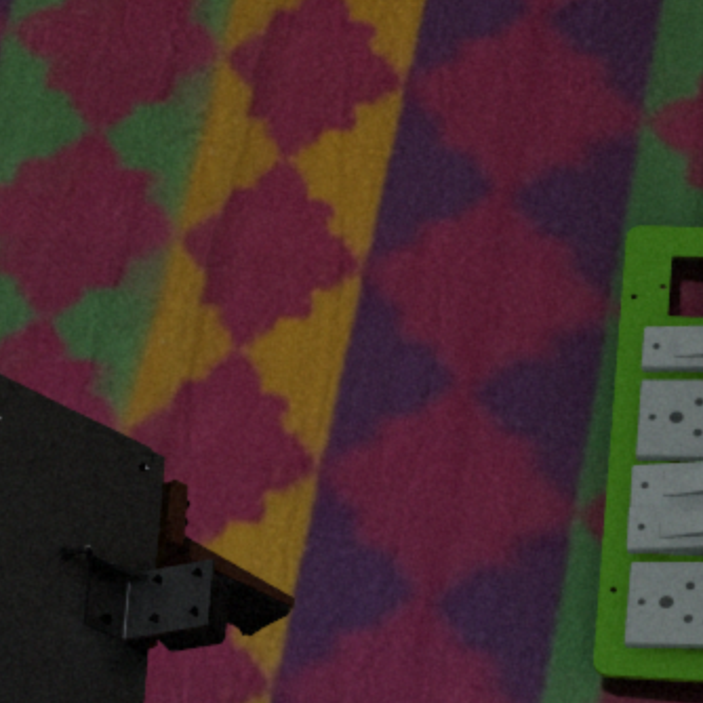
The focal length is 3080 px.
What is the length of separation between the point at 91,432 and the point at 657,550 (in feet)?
1.164

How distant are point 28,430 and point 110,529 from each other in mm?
48

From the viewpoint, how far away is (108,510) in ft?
3.712

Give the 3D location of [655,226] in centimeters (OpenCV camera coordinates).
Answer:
(14.7, -6.0, 150.5)

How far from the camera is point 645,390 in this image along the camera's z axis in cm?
144.9

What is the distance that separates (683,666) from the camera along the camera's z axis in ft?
4.499

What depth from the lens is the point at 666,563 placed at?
1.394 meters

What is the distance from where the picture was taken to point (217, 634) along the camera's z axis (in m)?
1.108

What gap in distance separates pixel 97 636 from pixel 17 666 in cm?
4.1

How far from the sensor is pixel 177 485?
3.826 feet

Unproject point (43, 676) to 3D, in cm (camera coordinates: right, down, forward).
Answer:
(-10.9, 11.5, 107.7)

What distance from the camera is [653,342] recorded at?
1463 mm

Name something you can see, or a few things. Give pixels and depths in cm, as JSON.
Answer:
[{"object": "green panel", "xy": [685, 449], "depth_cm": 142.7}]

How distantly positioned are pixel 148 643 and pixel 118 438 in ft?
0.266

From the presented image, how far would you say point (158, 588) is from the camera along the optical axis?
111.4 centimetres
